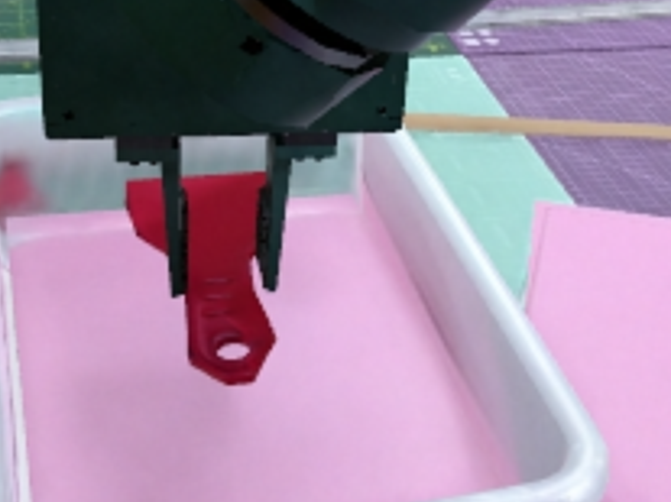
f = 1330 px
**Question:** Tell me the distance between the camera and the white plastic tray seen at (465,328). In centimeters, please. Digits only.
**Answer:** 69.9

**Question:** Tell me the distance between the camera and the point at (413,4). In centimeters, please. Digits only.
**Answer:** 23.2

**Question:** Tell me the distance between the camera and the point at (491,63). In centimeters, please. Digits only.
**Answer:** 111.2

